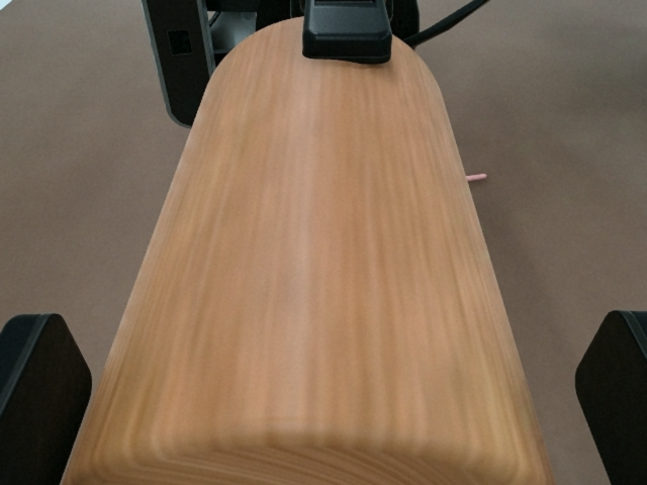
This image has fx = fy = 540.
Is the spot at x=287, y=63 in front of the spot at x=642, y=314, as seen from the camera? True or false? false
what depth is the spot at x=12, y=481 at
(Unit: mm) 73
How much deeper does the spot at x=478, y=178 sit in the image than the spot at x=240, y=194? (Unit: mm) 390
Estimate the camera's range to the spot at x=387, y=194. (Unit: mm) 97
